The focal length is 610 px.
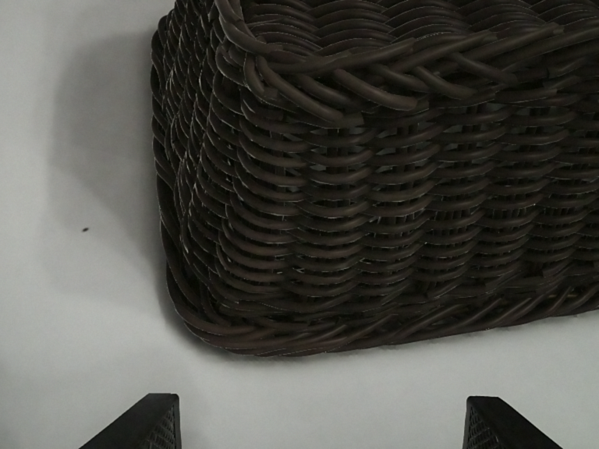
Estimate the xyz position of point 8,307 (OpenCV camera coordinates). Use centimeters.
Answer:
(-10.3, 3.0, 21.8)

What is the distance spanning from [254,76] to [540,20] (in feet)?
0.256

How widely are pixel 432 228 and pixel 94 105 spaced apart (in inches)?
6.66

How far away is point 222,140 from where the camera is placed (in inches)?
6.96

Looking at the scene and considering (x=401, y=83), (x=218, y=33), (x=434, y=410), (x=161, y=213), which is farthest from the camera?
(x=161, y=213)

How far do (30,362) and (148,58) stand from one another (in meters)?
0.155

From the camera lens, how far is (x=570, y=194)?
0.625ft

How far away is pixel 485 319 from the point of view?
0.711 ft

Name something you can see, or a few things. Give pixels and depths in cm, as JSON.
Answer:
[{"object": "dark brown woven basket", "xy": [408, 51], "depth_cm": 14.7}]

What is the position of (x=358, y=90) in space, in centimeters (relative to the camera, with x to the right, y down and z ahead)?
(1.4, -3.2, 14.3)

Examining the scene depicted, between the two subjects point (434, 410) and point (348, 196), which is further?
point (434, 410)

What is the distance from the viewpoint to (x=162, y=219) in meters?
0.231

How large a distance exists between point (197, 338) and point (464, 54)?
12.9cm

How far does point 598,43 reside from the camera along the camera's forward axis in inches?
6.08

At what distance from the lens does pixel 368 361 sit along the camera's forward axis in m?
0.212

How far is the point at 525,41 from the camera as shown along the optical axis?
5.91 inches

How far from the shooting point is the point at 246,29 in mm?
151

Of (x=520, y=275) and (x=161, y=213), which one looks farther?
(x=161, y=213)
